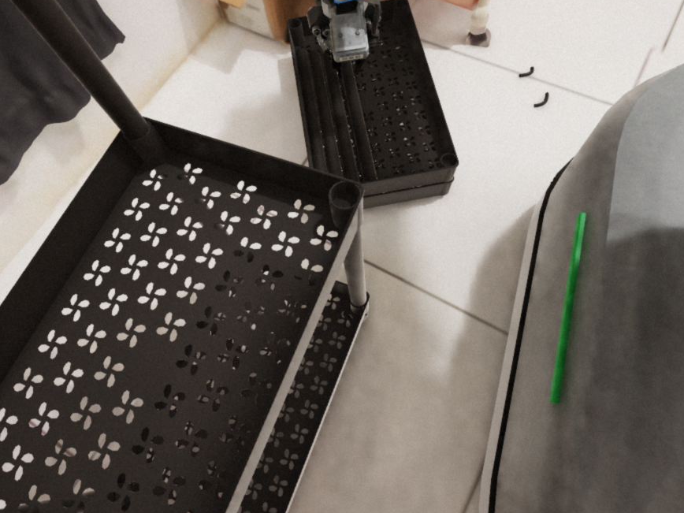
farther of point column 362, row 142 and point column 533, row 344 ... point column 362, row 142
the black tray seen at column 396, row 10 depth from viewpoint ... 27 inches
camera depth of the black pole seen at column 57, row 31 ... 9 inches
